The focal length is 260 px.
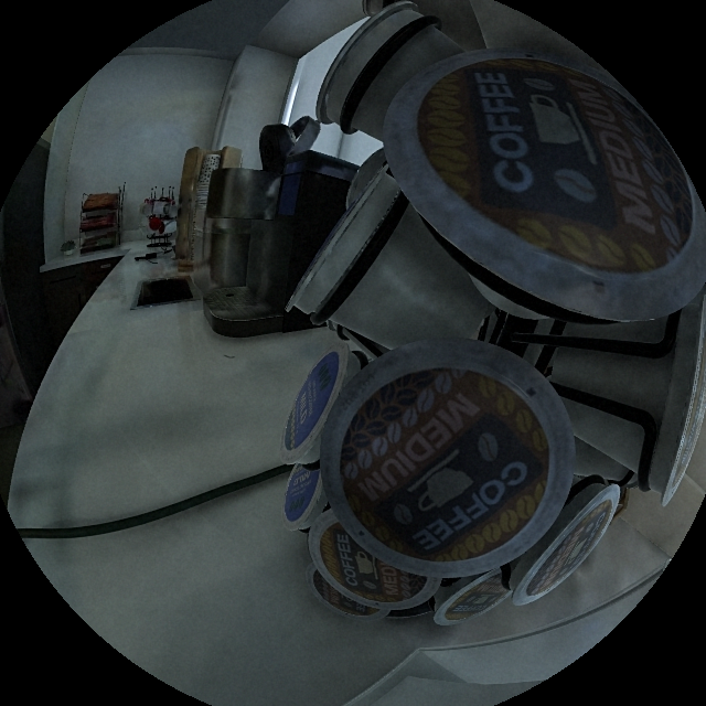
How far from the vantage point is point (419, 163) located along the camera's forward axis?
0.081ft

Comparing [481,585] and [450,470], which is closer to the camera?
[450,470]

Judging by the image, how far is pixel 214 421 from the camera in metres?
0.254

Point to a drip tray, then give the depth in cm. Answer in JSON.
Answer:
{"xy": [218, 323], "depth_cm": 40.8}

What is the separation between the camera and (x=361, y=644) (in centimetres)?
9.4

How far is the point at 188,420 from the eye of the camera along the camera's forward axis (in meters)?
0.244

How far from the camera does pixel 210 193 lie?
0.361 meters

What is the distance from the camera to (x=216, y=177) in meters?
0.342

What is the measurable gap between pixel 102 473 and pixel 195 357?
9.03 inches

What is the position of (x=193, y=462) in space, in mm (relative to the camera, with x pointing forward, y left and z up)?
(201, 151, -104)

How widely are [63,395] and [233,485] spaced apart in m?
0.299

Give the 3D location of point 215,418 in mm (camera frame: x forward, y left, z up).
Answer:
(258, 153, -73)

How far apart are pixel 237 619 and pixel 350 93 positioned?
0.254 m

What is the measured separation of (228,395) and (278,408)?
2.64 inches

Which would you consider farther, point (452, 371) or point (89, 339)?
point (89, 339)

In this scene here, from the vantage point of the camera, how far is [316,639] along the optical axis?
9.5cm

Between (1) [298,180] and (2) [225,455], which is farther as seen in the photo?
(1) [298,180]

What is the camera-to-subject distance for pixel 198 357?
351mm
